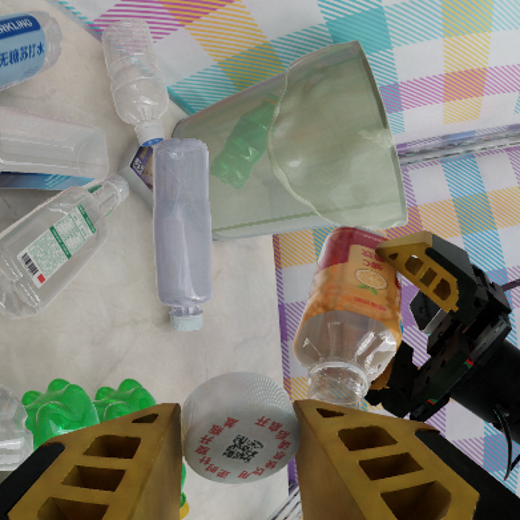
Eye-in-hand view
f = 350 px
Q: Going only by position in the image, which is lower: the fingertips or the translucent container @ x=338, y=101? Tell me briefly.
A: The fingertips are lower in the image.
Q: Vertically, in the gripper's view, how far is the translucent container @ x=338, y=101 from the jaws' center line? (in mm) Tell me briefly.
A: 109 millimeters up relative to the gripper axis.
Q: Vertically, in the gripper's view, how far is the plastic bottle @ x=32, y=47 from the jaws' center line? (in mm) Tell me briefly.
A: 156 millimeters up relative to the gripper axis.
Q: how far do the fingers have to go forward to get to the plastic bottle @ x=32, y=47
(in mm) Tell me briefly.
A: Around 191 millimeters to go.
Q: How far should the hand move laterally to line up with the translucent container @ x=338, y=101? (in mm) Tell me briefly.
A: 117 millimeters to the right, more or less.
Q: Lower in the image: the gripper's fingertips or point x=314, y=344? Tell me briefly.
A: In the image, the gripper's fingertips appear lower than point x=314, y=344.
